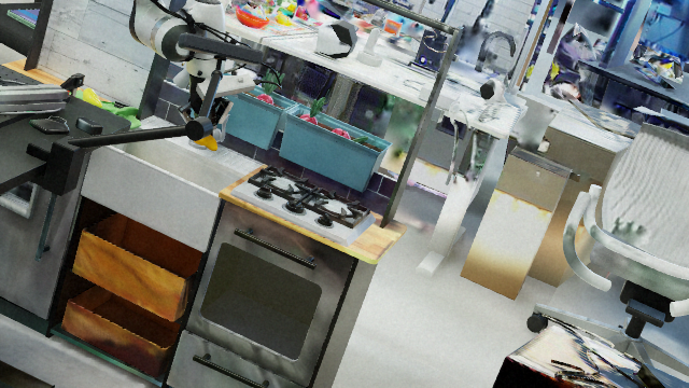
Between the spot at (497, 331) and the red radish located at (314, 109), how far is it? [feet]
About 4.4 ft.
Camera-to-oven door located at (287, 296) range? [feet]
About 8.9 ft.
The teal planter located at (325, 161) closer than 4.8 ft to the lens? Write 1 for yes and 0 for no.
0
is the camera less than 6 ft away from the spot at (168, 265)
Write 1 for yes and 0 for no.
0
Tell me which of the spot at (497, 331) and the spot at (72, 3) is more distant from the lens.
The spot at (497, 331).
What distance is the spot at (194, 148) from the camera at? [feet]
About 9.4 ft.
